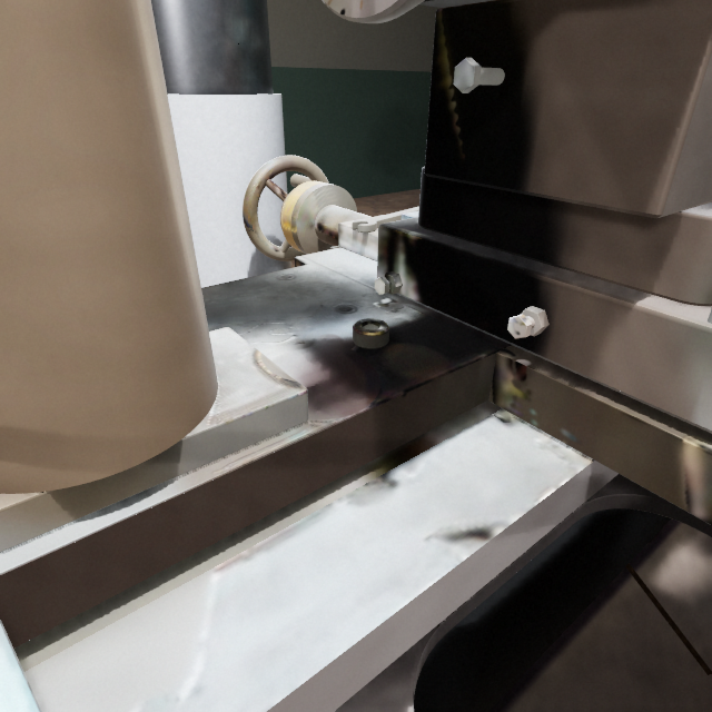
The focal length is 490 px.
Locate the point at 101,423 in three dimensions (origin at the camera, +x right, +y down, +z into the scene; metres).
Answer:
(-0.071, 0.019, 0.138)

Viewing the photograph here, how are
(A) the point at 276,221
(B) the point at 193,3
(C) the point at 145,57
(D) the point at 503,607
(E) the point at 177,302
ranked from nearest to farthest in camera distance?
(C) the point at 145,57 < (E) the point at 177,302 < (D) the point at 503,607 < (B) the point at 193,3 < (A) the point at 276,221

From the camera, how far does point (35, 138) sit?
10.8cm

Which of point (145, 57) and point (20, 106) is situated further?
point (145, 57)

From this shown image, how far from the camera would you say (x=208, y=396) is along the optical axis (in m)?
0.172

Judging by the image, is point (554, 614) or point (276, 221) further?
point (276, 221)

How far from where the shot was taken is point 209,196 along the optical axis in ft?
1.810

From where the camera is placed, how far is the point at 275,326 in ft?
0.886

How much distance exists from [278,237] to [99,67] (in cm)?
51.8

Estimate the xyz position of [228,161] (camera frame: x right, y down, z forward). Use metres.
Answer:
(-0.140, -0.214, 0.541)

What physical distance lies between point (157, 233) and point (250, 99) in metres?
0.464

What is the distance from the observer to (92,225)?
121mm

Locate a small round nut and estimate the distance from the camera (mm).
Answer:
[376,330], 245 mm

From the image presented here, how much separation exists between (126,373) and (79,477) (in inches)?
1.31

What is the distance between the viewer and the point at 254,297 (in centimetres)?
30.7

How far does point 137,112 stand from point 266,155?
1.561 feet

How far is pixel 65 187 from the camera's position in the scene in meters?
0.114

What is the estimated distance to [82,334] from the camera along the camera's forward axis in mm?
127
